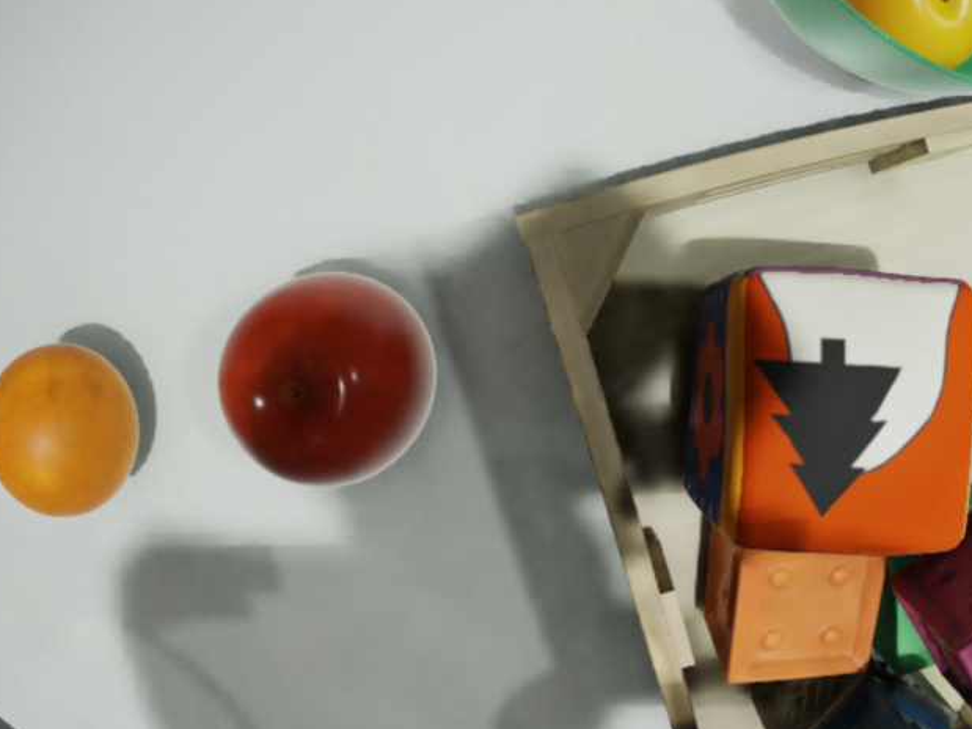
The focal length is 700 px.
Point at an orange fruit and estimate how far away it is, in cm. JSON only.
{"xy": [88, 437], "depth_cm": 22.2}
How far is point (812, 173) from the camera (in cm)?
23.9
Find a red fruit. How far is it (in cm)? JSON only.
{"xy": [302, 412], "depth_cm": 20.4}
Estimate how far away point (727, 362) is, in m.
0.189
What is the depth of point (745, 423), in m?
0.179
